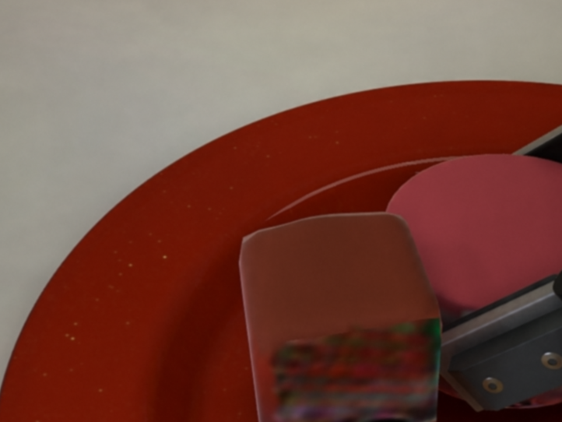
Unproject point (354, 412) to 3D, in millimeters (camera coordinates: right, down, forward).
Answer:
(15, 42, 200)

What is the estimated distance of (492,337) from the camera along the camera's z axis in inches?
8.39

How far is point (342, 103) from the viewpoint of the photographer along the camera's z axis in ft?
1.094

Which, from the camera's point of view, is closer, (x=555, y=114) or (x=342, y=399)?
(x=342, y=399)

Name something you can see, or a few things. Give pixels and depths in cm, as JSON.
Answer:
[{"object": "red box", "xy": [359, 339], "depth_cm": 18.8}]

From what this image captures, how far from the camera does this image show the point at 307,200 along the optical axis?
305 millimetres

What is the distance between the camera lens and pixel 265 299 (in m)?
0.192

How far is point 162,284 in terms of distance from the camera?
0.902 ft

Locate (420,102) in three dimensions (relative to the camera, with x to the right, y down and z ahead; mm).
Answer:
(48, -37, 333)

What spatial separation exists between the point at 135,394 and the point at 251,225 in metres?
0.071

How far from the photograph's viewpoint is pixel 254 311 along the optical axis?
0.192m

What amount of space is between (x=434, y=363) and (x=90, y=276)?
11.7cm

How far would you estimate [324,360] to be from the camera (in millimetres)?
189

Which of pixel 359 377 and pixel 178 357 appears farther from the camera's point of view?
pixel 178 357

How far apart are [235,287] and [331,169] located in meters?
0.052

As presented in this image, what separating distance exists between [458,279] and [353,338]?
0.162 ft

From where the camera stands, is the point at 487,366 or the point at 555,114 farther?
the point at 555,114

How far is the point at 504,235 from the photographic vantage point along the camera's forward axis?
24.0cm
